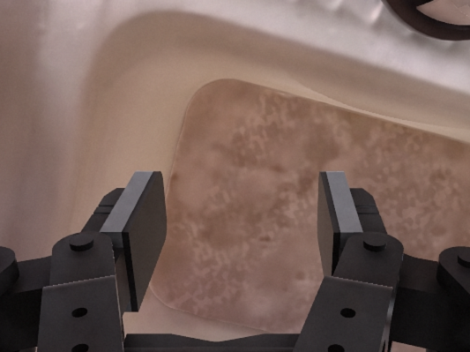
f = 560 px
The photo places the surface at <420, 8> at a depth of 0.258 m.
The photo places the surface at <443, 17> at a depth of 0.255 m.
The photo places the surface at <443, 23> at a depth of 0.264 m.
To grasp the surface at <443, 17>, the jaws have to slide right.
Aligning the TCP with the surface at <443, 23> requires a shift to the right.
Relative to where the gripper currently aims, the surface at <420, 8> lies 0.076 m right and 0.038 m up.
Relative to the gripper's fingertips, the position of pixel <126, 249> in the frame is lower.
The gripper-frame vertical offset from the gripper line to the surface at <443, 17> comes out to 0.034 m up.
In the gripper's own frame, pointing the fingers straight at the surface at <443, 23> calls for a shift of 0.089 m right and 0.030 m up.
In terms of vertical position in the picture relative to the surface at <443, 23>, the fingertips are further down.
